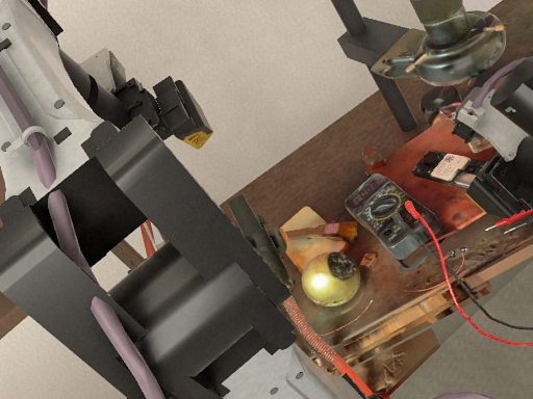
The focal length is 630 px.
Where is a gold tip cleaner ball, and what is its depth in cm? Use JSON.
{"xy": [326, 273], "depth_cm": 76.2}
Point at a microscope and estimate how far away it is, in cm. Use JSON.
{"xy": [453, 58], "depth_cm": 67.1}
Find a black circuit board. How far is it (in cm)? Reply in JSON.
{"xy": [451, 163], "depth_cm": 80.9}
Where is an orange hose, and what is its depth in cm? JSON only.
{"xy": [355, 377], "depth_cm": 72.8}
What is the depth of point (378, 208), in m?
0.792
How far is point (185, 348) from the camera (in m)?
0.296
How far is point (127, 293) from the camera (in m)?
0.303
